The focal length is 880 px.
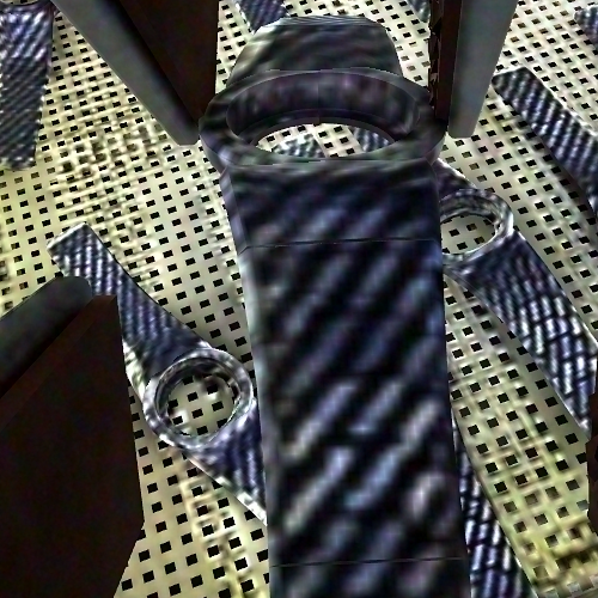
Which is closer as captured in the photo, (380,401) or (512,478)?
(380,401)

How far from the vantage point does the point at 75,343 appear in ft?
0.227

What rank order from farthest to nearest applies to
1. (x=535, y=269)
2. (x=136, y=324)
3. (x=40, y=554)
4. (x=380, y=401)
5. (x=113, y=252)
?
(x=113, y=252), (x=136, y=324), (x=535, y=269), (x=380, y=401), (x=40, y=554)

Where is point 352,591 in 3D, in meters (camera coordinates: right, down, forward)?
(0.005, 0.029, 0.086)

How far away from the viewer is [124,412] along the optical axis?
83 mm

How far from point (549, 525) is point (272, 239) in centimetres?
19.8

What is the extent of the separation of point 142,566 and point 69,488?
0.738ft

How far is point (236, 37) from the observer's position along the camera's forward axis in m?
0.417

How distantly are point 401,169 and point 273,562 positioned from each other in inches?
2.22

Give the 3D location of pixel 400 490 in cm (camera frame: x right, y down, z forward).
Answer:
(1.0, 2.0, 9.1)

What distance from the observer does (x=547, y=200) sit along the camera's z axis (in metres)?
0.346

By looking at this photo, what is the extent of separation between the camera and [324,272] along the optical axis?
10.4 centimetres

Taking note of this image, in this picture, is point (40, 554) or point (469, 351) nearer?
point (40, 554)

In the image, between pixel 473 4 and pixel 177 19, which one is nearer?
pixel 473 4

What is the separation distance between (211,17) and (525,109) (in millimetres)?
257

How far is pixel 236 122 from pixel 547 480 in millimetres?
184

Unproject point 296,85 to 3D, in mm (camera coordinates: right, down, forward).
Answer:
(-1, -36, 148)

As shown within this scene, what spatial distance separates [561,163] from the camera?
349 mm

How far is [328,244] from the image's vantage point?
10.6cm

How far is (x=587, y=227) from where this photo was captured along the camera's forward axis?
33.7 cm

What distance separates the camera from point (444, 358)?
0.328 ft

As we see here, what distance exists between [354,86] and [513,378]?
0.178m

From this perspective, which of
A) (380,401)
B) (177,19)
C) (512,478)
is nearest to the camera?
(380,401)
